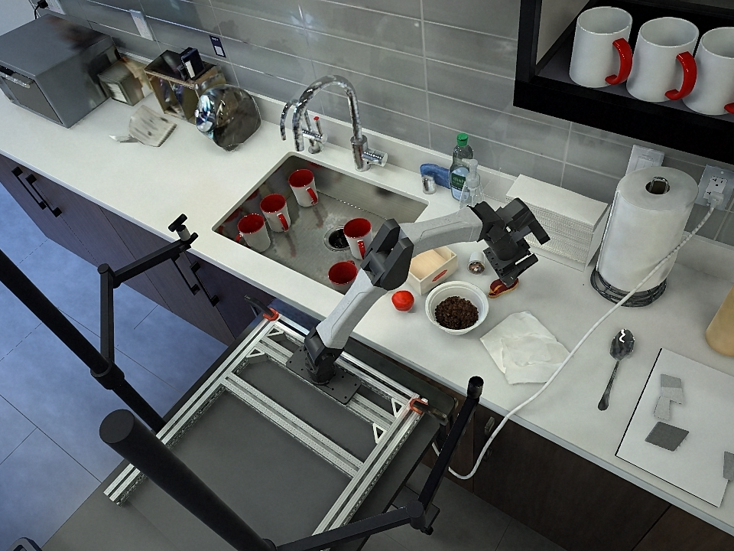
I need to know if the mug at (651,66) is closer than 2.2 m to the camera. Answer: Yep.
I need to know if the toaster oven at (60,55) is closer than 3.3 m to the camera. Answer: Yep.
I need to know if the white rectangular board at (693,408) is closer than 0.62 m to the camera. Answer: Nope.
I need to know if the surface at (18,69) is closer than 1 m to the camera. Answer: Nope.
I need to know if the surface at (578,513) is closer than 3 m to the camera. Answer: Yep.
